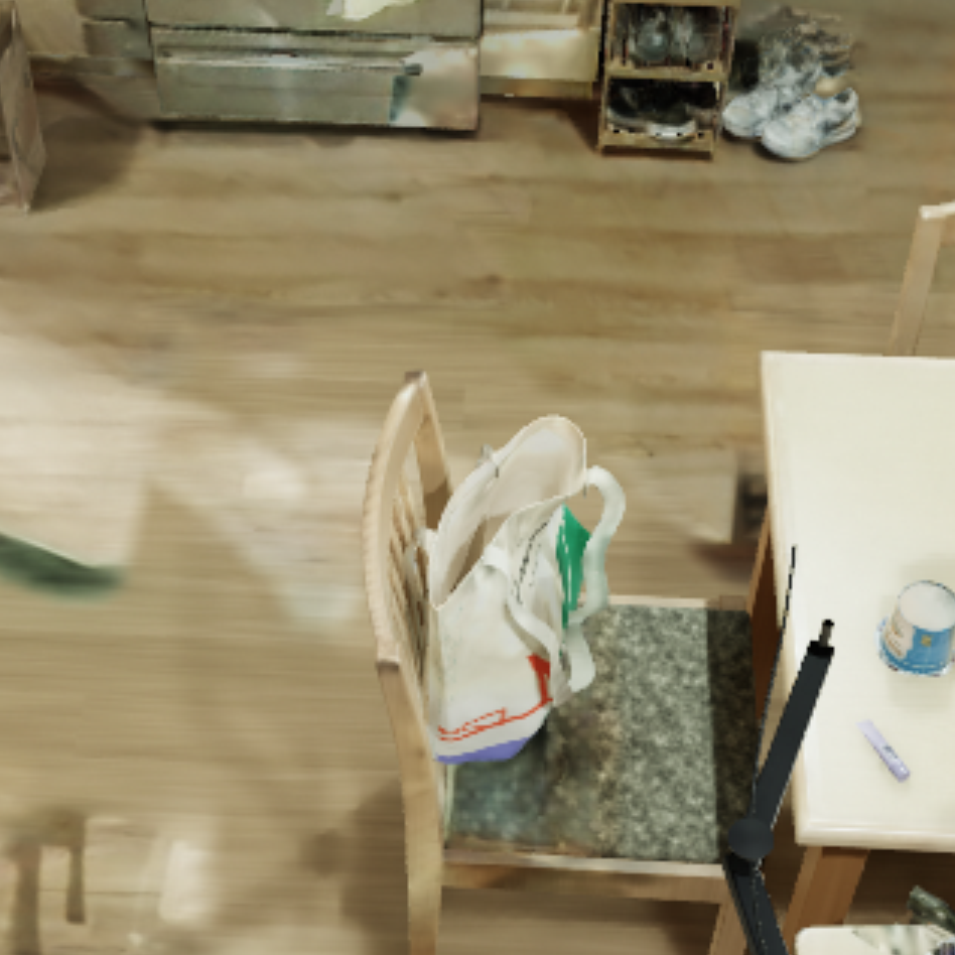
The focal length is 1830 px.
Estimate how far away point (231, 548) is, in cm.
328.9
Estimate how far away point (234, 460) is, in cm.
342.6
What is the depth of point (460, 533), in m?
2.419
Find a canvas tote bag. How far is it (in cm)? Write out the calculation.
Pixel: (491, 593)
Edges: (477, 761), (532, 423)
Size in pixels = √((532 - 477)² + (761 - 423)²) = 342 px
Real size ≈ 46.3 cm
Distance = focal length × real size / size in pixels = 1830 × 46.3 / 342 = 247.7 cm
